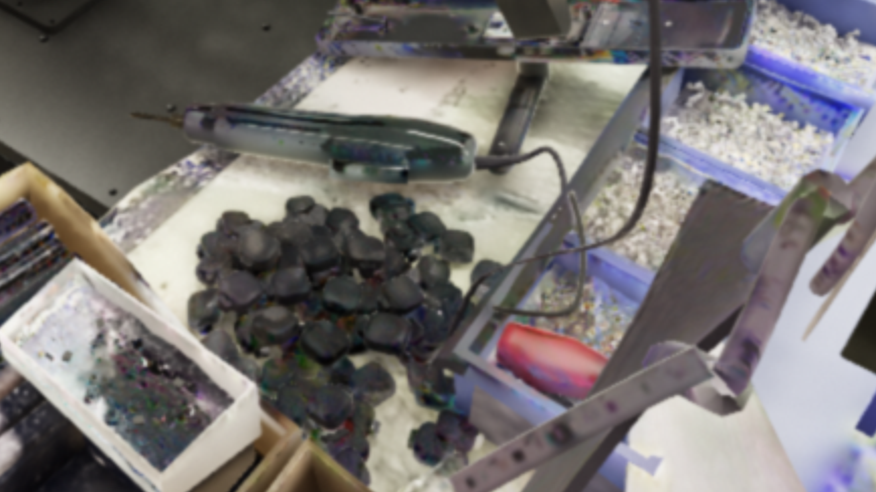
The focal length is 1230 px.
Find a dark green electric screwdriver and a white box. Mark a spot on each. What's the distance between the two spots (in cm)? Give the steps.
Dark green electric screwdriver: pixel (420, 148), depth ~ 91.8 cm
White box: pixel (130, 376), depth ~ 73.6 cm
Difference across the image ~ 24.1 cm
Depth difference = 91.8 - 73.6 = 18.2 cm
Straight-line distance = sqrt(difference across the image**2 + depth difference**2) = sqrt(24.1**2 + 18.2**2) = 30.2 cm
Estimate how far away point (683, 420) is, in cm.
71.3
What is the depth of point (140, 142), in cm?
145.5
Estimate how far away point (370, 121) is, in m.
0.935
